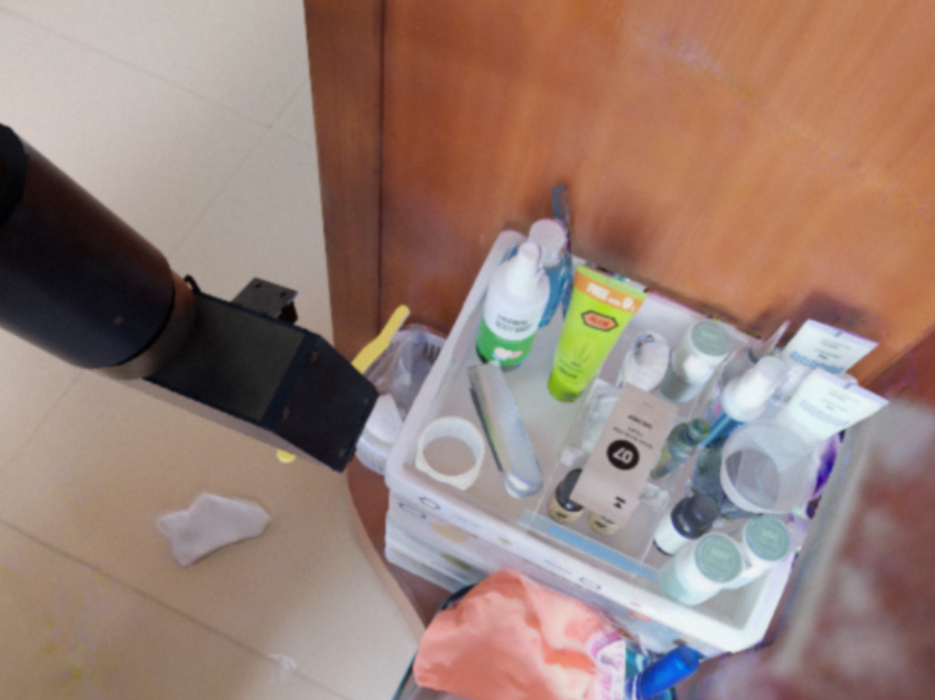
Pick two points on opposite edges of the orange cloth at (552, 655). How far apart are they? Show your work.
Physical size ≈ 14.0 cm
Edges: (434, 618), (623, 678)
Size in pixels = √((623 − 434)² + (678 − 618)²) = 198 px
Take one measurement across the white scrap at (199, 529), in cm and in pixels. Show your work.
Physical size ≈ 8.9 cm
Edges: (171, 543), (251, 506)
Size in pixels = √((251 − 171)² + (543 − 506)²) = 88 px
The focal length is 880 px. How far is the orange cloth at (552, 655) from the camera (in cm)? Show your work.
Distance from the camera = focal length × physical size ÷ size in pixels = 880 × 14.0 ÷ 198 = 62.2 cm
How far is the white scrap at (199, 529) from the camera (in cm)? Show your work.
Distance from the camera = focal length × physical size ÷ size in pixels = 880 × 8.9 ÷ 88 = 89.0 cm
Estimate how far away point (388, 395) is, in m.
0.81
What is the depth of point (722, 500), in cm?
57.5
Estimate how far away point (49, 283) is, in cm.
28.9
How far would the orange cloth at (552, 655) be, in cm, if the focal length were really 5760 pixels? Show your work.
Distance from the camera = focal length × physical size ÷ size in pixels = 5760 × 14.0 ÷ 198 = 407.3 cm
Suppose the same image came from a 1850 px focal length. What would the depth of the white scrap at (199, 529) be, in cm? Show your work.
Distance from the camera = focal length × physical size ÷ size in pixels = 1850 × 8.9 ÷ 88 = 187.1 cm
